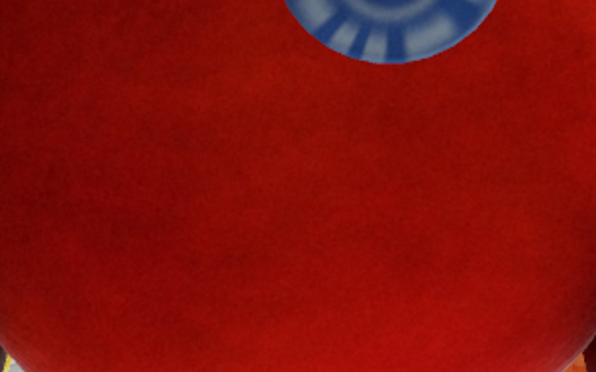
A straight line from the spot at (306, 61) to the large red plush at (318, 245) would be 0.7 inches long.
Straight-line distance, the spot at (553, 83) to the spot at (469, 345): 1.0 inches.
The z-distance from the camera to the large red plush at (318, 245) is 4.7 inches.
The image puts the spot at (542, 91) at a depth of 4.8 inches.
